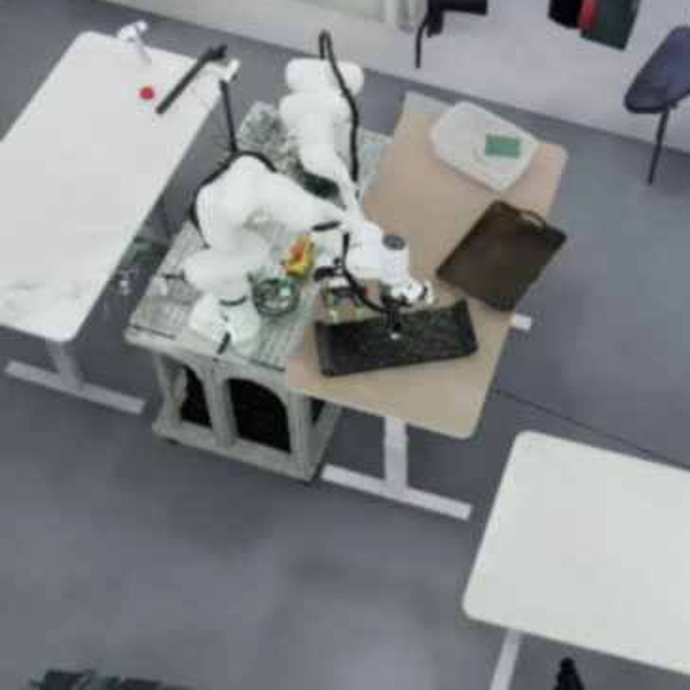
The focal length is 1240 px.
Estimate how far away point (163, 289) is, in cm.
402.6
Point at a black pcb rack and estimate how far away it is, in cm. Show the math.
Pixel: (325, 349)
Edge pixels: (316, 350), (473, 327)
Span in the image = √((473 - 316)² + (350 - 327)²) = 159 px
Real span ≈ 48.3 cm
Depth = focal length × real span / span in the image = 1240 × 48.3 / 159 = 376.7 cm
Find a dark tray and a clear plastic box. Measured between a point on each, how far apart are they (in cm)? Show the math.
Dark tray: at (499, 256), depth ≈ 405.0 cm
Clear plastic box: at (499, 175), depth ≈ 410.8 cm
Gap in the image plane ≈ 27.2 cm
Depth gap = 410.8 - 405.0 = 5.8 cm
Total distance = √(gap in the image plane² + depth gap²) = √(27.2² + 5.8²) = 27.8 cm
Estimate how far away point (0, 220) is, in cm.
408.0
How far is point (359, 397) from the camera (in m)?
3.73
